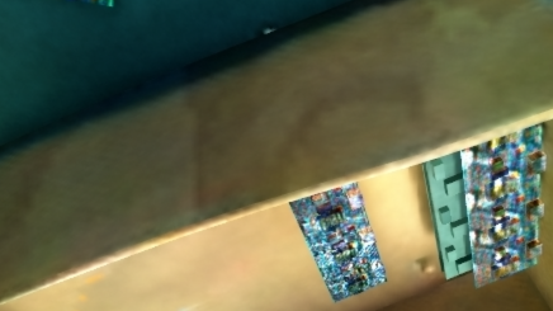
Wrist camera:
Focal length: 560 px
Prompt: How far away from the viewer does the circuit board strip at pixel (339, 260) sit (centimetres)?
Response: 27.2 centimetres

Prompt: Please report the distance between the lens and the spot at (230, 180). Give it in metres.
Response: 0.145 metres

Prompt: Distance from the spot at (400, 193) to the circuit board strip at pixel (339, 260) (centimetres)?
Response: 4.5 centimetres

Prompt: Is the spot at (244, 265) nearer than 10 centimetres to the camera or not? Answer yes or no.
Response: no

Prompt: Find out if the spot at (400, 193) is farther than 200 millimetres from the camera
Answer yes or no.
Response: yes

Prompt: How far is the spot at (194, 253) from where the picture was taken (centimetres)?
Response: 25.0 centimetres

